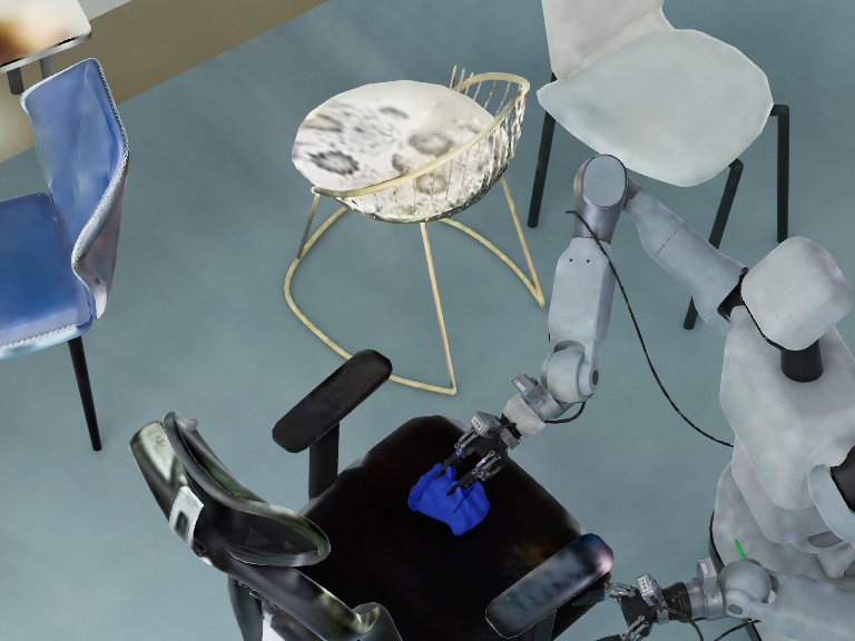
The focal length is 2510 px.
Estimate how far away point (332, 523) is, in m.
4.529
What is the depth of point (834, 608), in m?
4.301
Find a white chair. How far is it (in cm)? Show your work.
Position in the image: (675, 100)
Edge pixels: (544, 114), (789, 131)
Size in pixels = √((789 - 544)² + (131 - 114)²) = 246 px
Real size ≈ 52.9 cm
Distance = focal length · real size / size in pixels = 2510 · 52.9 / 246 = 539.8 cm
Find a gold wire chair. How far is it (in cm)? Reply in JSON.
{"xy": [446, 214], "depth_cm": 509.4}
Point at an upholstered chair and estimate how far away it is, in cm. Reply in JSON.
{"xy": [77, 170], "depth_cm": 501.2}
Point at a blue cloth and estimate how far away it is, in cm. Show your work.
Position in the image: (453, 506)
Edge pixels: (418, 480), (484, 518)
Size in pixels = √((484 - 418)² + (518 - 480)²) = 76 px
Real size ≈ 13.6 cm
Distance = focal length · real size / size in pixels = 2510 · 13.6 / 76 = 449.2 cm
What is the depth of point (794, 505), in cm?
437.0
